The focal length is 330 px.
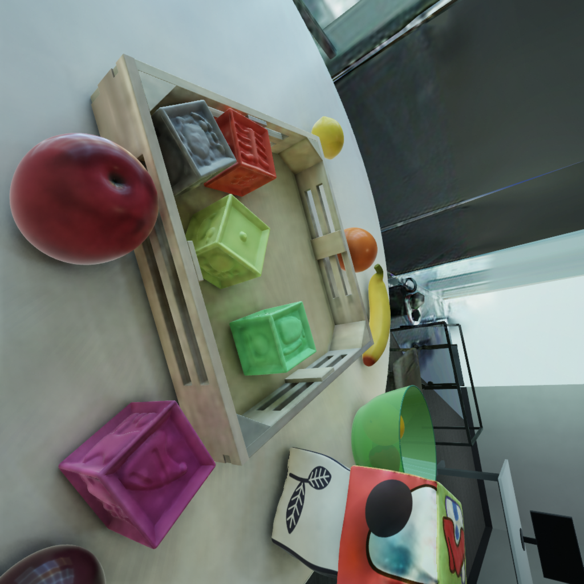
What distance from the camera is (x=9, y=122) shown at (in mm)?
209

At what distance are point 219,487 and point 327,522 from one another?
9.7 cm

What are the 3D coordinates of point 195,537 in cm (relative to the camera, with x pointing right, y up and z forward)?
(-7.5, -19.1, 25.5)

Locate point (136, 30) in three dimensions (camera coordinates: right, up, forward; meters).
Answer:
(-0.145, 0.244, 0.305)

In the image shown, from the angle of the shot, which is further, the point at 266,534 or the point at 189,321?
the point at 266,534

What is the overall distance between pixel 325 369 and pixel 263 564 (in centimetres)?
18.7

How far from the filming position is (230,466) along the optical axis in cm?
29.4

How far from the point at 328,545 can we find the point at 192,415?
15.7cm

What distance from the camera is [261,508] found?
1.027ft

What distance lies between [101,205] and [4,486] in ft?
0.52

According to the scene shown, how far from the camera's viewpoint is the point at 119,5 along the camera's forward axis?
295 mm

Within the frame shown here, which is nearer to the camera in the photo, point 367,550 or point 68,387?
point 68,387

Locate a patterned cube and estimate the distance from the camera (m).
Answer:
(300,500), 0.309 m

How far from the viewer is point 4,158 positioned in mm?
204

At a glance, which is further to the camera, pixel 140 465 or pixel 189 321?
pixel 189 321

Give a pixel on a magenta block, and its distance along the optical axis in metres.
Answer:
[141,441], 0.185 metres

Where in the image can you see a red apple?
(69, 217)

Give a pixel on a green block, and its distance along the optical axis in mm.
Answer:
(275, 329), 285 mm

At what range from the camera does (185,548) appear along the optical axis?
0.25 meters

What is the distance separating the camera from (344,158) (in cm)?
66.0

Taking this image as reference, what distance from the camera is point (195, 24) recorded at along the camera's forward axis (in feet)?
1.22

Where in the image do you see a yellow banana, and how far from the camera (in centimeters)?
[380, 334], 55.1 centimeters
